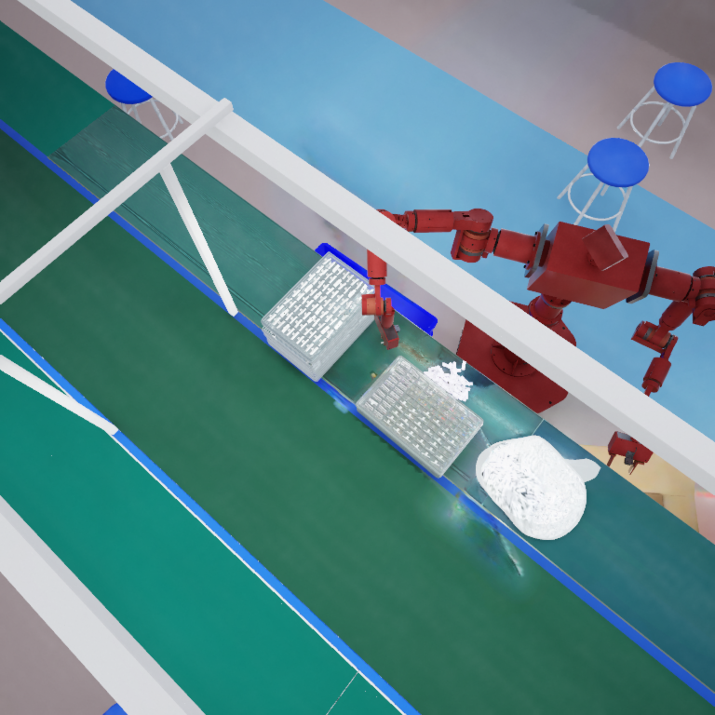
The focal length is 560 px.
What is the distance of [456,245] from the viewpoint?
1877 millimetres

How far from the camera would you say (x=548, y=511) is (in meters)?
1.910

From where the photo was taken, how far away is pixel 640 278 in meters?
1.728

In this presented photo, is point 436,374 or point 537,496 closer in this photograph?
point 537,496

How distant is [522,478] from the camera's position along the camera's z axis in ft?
6.436

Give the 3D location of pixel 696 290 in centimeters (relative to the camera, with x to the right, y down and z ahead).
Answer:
(107.3, -21.0, 176.1)

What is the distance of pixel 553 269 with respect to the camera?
1.754 meters

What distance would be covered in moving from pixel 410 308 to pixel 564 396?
0.859 m

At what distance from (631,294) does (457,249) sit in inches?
22.36

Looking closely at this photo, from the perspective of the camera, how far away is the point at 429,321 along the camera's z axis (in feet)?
8.887

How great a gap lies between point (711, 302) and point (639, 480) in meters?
0.939

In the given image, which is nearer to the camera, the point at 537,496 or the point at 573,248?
the point at 573,248

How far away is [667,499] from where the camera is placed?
2.322 meters

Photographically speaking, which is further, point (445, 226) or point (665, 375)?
point (665, 375)

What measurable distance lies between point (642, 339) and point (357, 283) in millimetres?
1097

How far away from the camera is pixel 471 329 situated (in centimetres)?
283.1

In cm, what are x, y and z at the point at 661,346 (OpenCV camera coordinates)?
(114.0, -4.0, 209.0)
